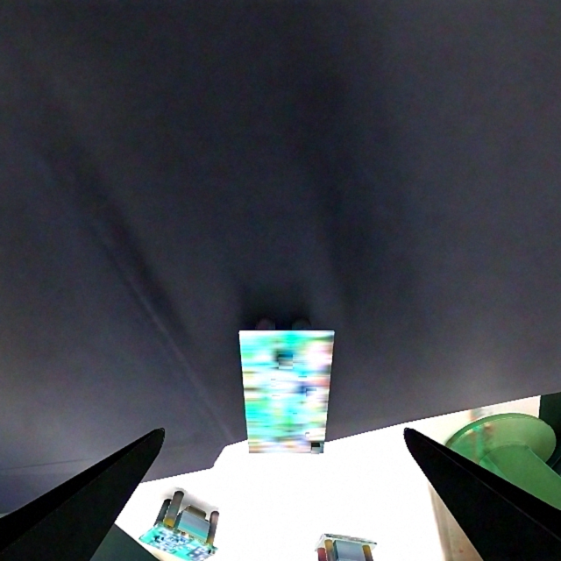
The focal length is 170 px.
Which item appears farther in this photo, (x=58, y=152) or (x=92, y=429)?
(x=92, y=429)

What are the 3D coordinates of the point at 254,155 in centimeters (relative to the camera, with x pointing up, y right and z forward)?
(4.7, -1.0, 6.4)

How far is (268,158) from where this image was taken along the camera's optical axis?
0.07m

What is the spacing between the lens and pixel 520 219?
0.07 m

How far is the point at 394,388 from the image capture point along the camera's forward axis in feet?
0.32

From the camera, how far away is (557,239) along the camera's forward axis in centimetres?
7.2

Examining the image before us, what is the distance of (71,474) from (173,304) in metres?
0.16

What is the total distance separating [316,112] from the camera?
0.06m

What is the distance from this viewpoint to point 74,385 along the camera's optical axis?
3.85 inches

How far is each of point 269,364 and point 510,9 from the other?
0.448 feet

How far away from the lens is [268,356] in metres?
0.06

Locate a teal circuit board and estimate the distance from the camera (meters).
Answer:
[295, 367], 0.064 meters

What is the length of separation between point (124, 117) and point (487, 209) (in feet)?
0.47

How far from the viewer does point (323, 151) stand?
0.06 meters

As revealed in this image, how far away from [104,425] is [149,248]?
0.12 metres

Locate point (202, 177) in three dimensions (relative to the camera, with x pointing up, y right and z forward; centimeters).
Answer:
(4.0, -3.0, 6.7)

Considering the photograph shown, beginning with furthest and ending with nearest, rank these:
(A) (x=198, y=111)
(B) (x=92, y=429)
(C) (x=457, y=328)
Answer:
(B) (x=92, y=429), (C) (x=457, y=328), (A) (x=198, y=111)
